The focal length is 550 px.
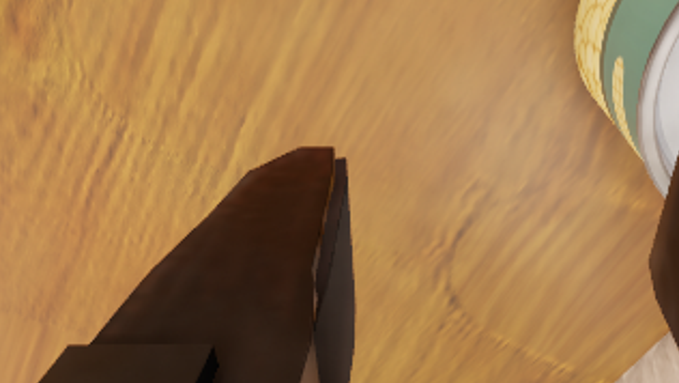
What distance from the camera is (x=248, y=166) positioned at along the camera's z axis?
0.18 metres

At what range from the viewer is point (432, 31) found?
147mm

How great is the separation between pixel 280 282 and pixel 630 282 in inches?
6.58

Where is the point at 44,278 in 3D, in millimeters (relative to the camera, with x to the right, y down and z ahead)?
(-99, 30, 213)

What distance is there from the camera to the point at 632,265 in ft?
0.57

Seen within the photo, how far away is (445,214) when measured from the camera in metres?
0.17

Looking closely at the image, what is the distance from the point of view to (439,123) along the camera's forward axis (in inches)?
6.30

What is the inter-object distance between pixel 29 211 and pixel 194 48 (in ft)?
0.28

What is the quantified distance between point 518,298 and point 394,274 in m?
0.04

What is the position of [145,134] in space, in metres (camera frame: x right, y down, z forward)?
(-0.056, -0.018, 0.177)

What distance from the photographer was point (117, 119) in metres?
0.18

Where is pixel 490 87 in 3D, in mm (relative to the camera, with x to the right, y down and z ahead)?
(46, -31, 152)

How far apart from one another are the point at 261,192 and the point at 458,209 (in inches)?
4.62

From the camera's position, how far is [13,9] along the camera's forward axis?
6.45 inches

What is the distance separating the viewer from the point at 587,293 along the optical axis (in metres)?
0.18

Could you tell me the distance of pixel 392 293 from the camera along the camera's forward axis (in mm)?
195
